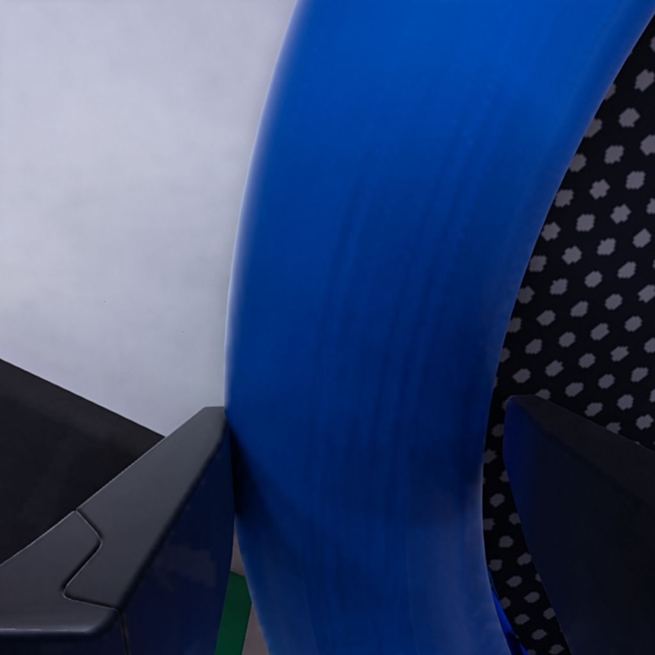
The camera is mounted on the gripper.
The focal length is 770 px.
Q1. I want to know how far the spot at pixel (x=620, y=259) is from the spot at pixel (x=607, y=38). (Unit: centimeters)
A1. 5.5

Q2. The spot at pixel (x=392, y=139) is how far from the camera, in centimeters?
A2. 7.7

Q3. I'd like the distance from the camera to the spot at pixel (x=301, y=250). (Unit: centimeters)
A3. 8.4

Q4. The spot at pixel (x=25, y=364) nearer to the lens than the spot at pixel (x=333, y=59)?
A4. No

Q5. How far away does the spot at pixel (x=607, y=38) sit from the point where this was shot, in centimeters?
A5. 7.6

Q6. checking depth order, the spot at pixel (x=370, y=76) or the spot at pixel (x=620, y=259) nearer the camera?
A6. spot at pixel (x=370, y=76)

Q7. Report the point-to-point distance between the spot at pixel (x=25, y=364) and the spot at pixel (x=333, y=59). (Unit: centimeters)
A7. 10.1

